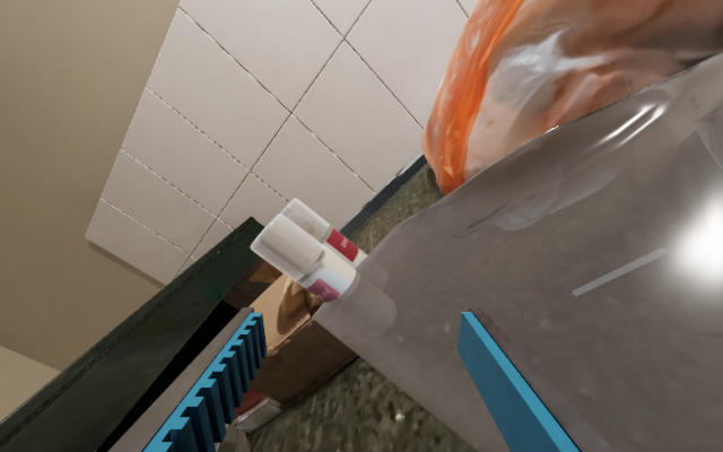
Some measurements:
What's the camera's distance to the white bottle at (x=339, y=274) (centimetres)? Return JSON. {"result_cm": 25}
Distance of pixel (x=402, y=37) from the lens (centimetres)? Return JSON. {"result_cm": 49}
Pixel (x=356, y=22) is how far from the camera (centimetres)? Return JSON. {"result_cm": 48}
